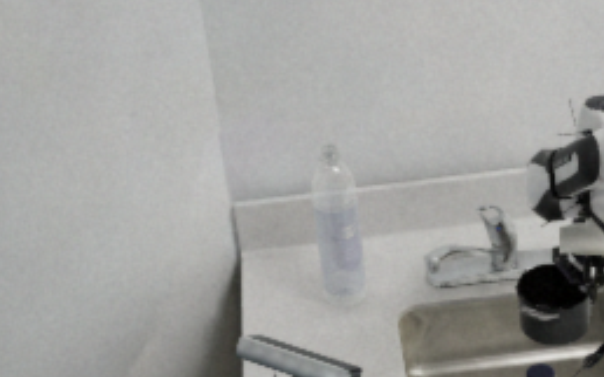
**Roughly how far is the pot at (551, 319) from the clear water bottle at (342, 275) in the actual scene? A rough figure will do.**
37 cm

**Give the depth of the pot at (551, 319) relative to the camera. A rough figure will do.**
227 cm

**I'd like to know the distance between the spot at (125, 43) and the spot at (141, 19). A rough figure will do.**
5 cm

